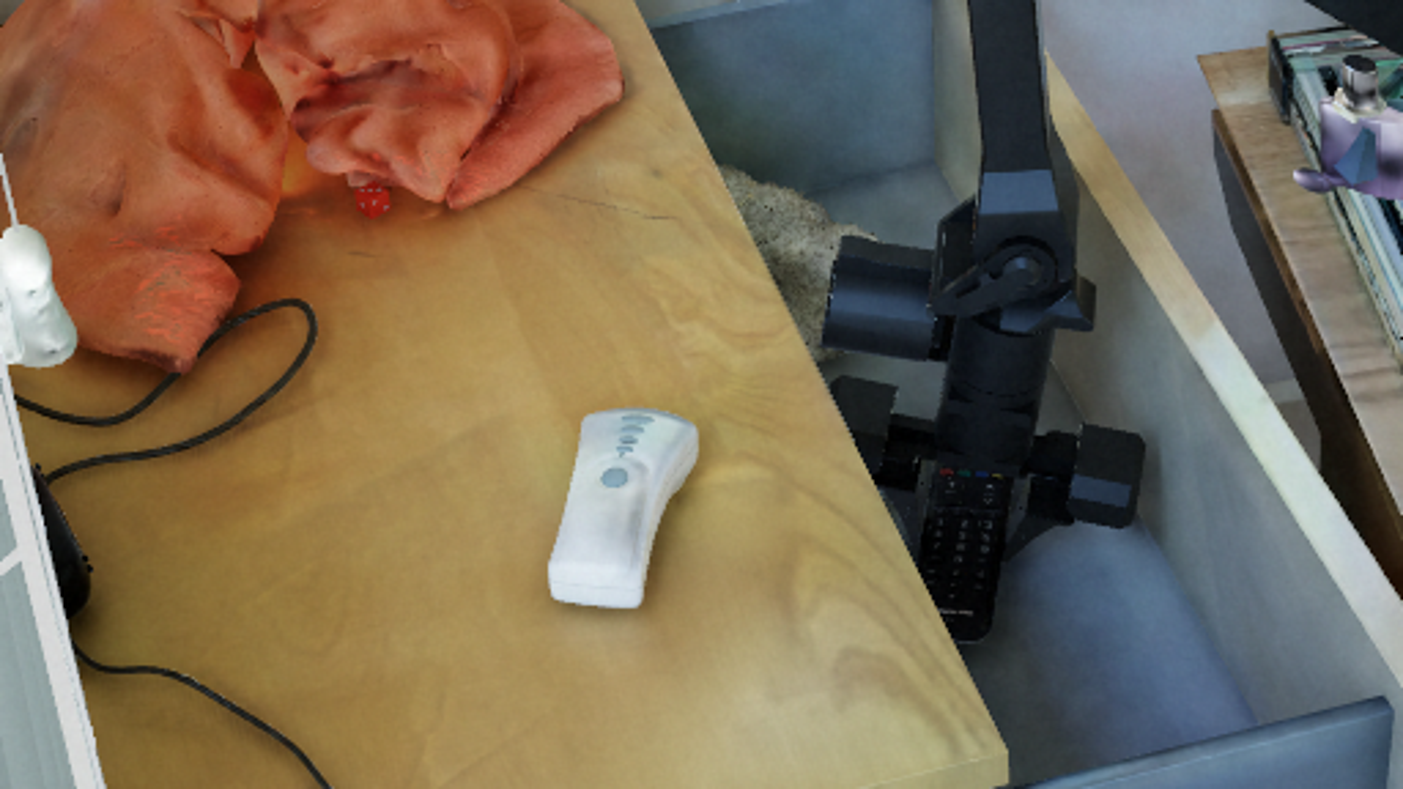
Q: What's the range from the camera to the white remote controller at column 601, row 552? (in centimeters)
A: 174 centimeters.
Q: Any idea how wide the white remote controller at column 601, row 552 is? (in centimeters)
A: 5 centimeters.
